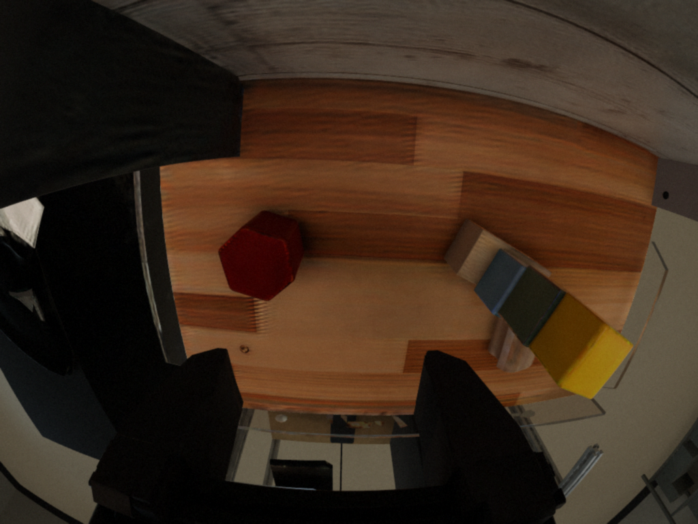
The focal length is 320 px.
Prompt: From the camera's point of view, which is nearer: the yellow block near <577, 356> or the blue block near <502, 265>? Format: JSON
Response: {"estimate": "yellow block"}

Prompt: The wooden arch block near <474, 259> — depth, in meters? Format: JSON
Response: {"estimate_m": 0.172}

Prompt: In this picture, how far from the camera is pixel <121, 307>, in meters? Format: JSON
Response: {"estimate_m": 0.367}

